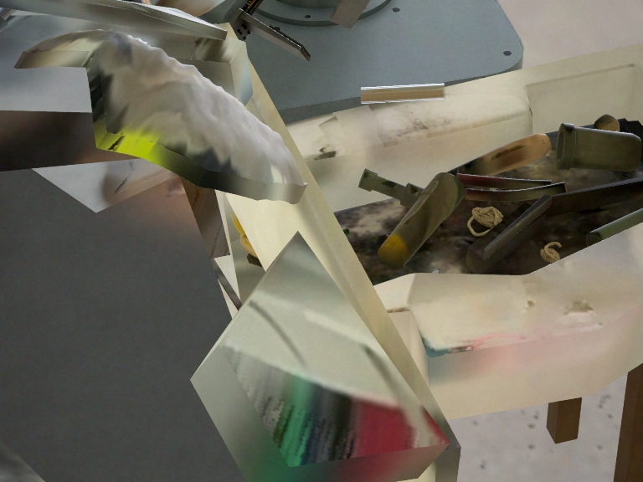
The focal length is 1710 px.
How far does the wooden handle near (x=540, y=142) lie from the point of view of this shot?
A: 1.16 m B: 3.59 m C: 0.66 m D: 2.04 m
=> D
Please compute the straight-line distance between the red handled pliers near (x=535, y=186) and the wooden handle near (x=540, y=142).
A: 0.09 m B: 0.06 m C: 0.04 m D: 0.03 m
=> B
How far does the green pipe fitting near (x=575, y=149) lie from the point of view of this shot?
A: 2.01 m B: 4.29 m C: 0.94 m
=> A
